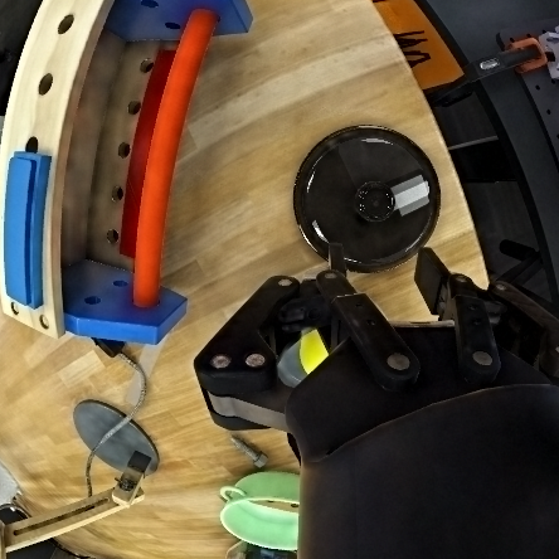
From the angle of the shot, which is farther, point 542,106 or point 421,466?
point 542,106

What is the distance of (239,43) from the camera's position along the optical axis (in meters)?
0.217

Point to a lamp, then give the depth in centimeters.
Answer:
(137,460), 35.2 centimeters

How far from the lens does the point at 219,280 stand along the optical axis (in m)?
0.281

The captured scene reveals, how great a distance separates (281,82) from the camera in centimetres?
22.4

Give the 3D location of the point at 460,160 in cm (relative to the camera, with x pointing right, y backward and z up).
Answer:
(31.3, -46.1, 21.8)

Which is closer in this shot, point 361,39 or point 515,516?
point 515,516

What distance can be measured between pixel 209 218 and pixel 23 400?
0.496 m

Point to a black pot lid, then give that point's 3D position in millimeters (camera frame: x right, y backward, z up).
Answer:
(356,203), at (54, -213, 55)

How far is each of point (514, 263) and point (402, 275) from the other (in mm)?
1031

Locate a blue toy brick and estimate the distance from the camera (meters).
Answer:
(18, 213), 0.139 meters

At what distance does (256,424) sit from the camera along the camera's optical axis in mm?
90

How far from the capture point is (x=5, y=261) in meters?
0.150

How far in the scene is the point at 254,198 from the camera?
0.840 feet

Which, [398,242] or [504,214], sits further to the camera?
[504,214]

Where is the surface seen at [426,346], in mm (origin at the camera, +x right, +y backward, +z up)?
(45, -87, -21)

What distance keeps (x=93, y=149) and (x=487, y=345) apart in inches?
12.77

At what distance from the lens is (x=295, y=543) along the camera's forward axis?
0.343 metres

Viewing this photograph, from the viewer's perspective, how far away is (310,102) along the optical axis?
22.7cm

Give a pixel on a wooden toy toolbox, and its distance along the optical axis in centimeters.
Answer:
(93, 108), 22.0 centimeters

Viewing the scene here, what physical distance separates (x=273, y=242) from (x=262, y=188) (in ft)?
0.154
